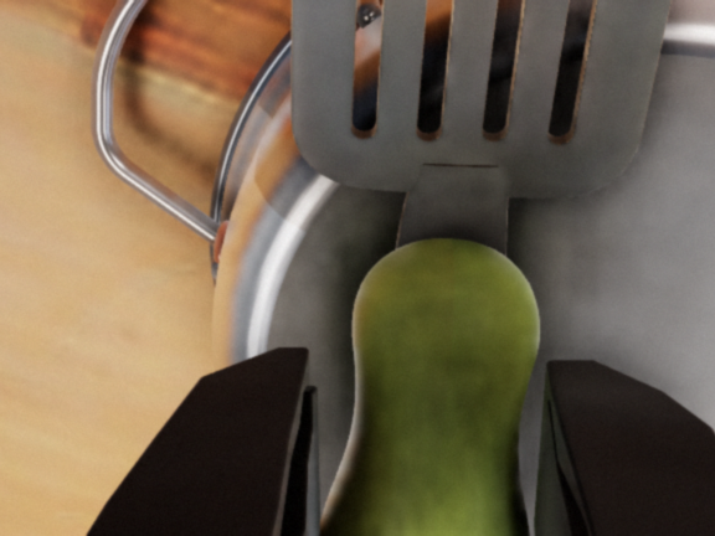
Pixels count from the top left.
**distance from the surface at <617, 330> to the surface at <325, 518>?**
3.8 cm

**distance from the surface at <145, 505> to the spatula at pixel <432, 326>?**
3.0 cm

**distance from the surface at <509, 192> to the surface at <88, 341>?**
8.0 cm

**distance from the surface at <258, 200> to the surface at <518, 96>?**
3.2 cm

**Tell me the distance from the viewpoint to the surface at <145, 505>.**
8.9 cm

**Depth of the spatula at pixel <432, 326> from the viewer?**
10.2 cm

